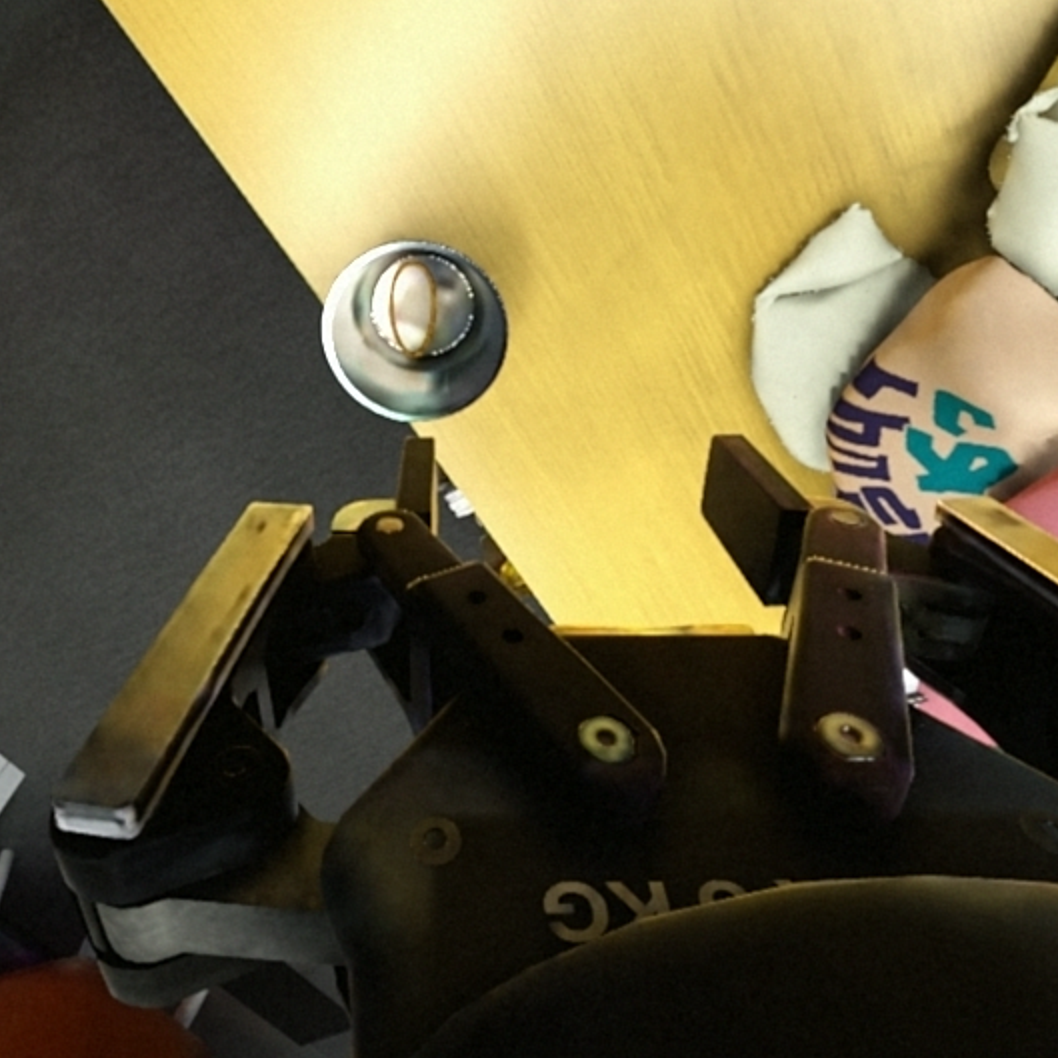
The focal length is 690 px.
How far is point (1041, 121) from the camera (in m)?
0.253
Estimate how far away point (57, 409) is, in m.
1.181
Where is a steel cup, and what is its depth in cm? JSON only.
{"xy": [383, 367], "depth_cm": 33.8}
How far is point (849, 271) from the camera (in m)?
0.314
